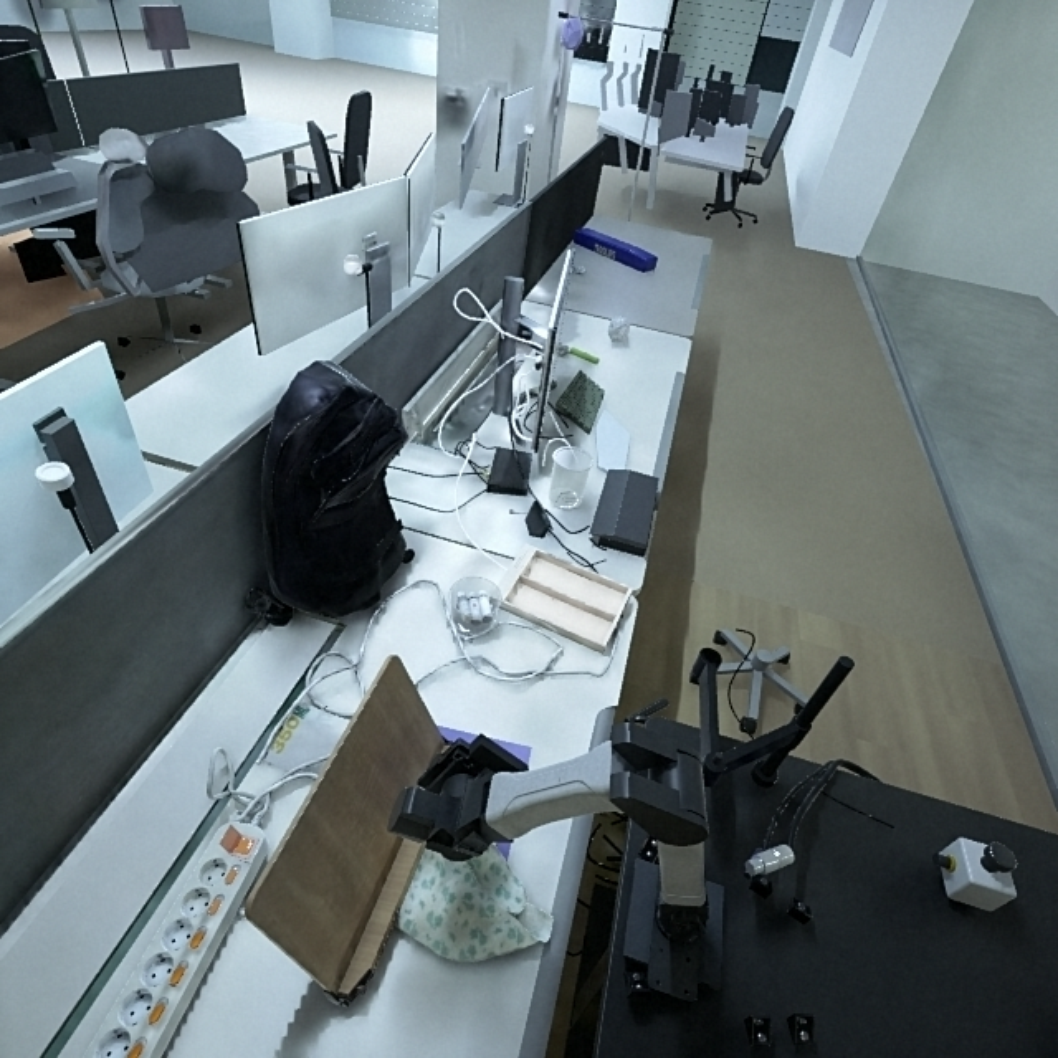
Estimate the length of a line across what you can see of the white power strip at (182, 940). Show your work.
Physical size ≈ 8.5 cm
Edge pixels: (159, 927), (212, 958)
Size in the image = √((212 - 159)² + (958 - 927)²) = 61 px
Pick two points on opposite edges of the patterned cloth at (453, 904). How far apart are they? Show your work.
Physical size ≈ 19.0 cm
Edge pixels: (402, 908), (527, 899)
Size in the image = √((527 - 402)² + (908 - 899)²) = 125 px
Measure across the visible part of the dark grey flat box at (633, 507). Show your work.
Physical size ≈ 14.7 cm
Edge pixels: (599, 499), (652, 513)
Size in the image = √((652 - 599)² + (513 - 499)²) = 55 px
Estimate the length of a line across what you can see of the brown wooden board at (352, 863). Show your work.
Physical size ≈ 39.3 cm
Edge pixels: (296, 963), (434, 721)
Size in the image = √((434 - 296)² + (963 - 721)²) = 279 px
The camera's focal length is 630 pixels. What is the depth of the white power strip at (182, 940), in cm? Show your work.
Depth = focal length × physical size / size in the image = 630 × 8.5 / 61 = 87.8 cm
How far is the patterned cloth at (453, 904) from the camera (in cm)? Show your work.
Depth = focal length × physical size / size in the image = 630 × 19.0 / 125 = 95.8 cm
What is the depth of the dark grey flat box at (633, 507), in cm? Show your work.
Depth = focal length × physical size / size in the image = 630 × 14.7 / 55 = 168.4 cm
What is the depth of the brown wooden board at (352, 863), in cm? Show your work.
Depth = focal length × physical size / size in the image = 630 × 39.3 / 279 = 88.7 cm
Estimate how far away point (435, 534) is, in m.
1.594
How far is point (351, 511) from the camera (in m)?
1.262
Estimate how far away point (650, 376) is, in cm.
240.3
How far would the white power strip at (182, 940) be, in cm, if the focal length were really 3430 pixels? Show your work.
Depth = focal length × physical size / size in the image = 3430 × 8.5 / 61 = 478.0 cm
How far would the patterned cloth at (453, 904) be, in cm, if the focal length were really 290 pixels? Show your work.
Depth = focal length × physical size / size in the image = 290 × 19.0 / 125 = 44.1 cm
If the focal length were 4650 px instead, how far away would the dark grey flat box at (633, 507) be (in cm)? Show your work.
Depth = focal length × physical size / size in the image = 4650 × 14.7 / 55 = 1242.8 cm
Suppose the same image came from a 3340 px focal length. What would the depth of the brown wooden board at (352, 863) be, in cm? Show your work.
Depth = focal length × physical size / size in the image = 3340 × 39.3 / 279 = 470.5 cm
